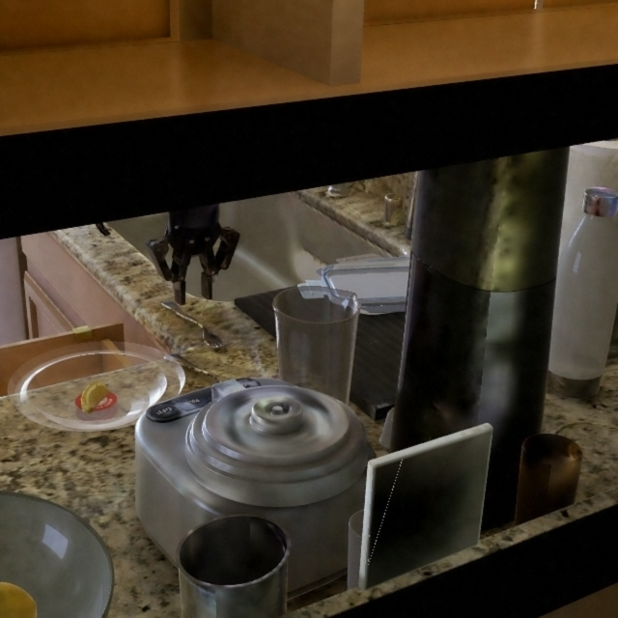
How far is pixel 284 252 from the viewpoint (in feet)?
7.393

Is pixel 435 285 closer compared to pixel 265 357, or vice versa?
pixel 435 285

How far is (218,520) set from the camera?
905mm

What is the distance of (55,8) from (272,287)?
1.421m

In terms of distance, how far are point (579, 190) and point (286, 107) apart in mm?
865

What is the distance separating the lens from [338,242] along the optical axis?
2.061m

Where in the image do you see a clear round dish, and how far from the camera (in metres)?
(126, 381), 1.386 metres

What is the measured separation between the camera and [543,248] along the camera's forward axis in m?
1.015

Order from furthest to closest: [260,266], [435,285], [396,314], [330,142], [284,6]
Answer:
1. [260,266]
2. [396,314]
3. [435,285]
4. [284,6]
5. [330,142]

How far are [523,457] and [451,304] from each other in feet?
0.542

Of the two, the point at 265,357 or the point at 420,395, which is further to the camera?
the point at 265,357

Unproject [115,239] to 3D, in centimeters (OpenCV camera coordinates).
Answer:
(-34.5, -12.3, 186.8)

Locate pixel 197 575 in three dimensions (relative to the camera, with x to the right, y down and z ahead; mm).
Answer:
(-97, 232, 914)

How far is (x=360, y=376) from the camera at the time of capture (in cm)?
139.7

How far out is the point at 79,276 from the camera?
1.934m

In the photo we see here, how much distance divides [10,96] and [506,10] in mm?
594

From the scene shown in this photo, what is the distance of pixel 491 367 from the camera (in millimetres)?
1049

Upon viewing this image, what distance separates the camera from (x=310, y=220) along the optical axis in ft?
7.026
